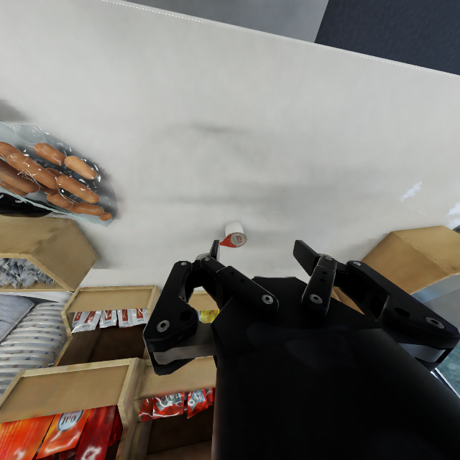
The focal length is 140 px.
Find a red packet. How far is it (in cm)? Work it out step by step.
Position in the image: (200, 405)
Edges: (194, 391), (197, 412)
Apparent size = sqrt((197 - 194)^2 + (412 - 391)^2) = 21 px
Physical size: about 3.7 cm
Distance = focal length * physical size / apparent size = 140 * 3.7 / 21 = 24.7 cm
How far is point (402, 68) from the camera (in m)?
0.122
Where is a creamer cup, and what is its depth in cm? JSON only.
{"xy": [233, 236], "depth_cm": 20.5}
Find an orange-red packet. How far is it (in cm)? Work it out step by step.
Position in the image: (73, 424)
Edges: (49, 427), (78, 440)
Apparent size = sqrt((78 - 49)^2 + (440 - 427)^2) = 32 px
Physical size: about 4.4 cm
Distance = focal length * physical size / apparent size = 140 * 4.4 / 32 = 19.2 cm
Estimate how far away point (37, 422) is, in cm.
19.0
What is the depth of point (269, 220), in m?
0.229
